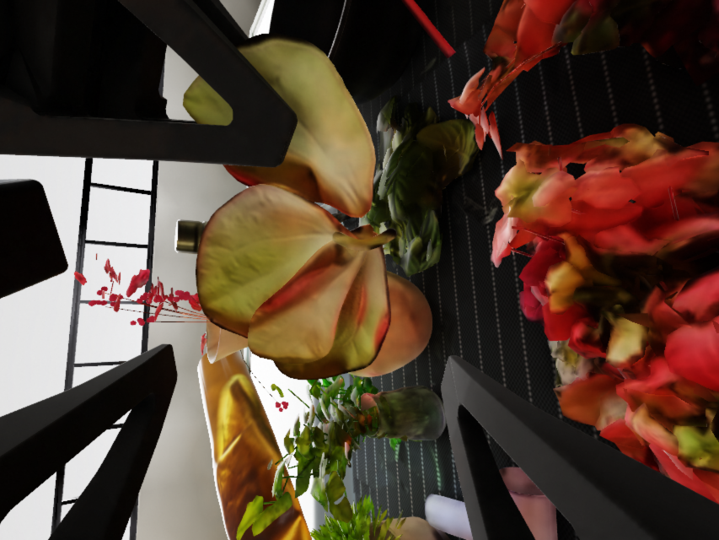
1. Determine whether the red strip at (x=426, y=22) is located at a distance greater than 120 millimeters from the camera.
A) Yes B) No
A
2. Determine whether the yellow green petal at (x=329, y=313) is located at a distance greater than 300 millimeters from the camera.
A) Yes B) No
B
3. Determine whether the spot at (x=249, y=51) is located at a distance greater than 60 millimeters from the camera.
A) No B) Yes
B
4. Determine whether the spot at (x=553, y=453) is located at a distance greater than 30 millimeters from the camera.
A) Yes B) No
A
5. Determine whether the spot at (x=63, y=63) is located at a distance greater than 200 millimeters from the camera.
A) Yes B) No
B
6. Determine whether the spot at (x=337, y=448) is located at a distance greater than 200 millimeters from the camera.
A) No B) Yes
B
